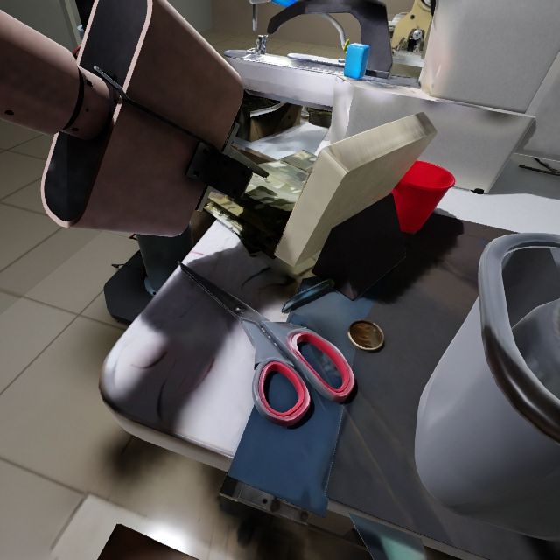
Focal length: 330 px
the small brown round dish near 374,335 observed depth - 300 mm
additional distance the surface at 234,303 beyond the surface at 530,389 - 199 mm
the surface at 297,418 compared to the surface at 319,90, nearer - The surface at 297,418
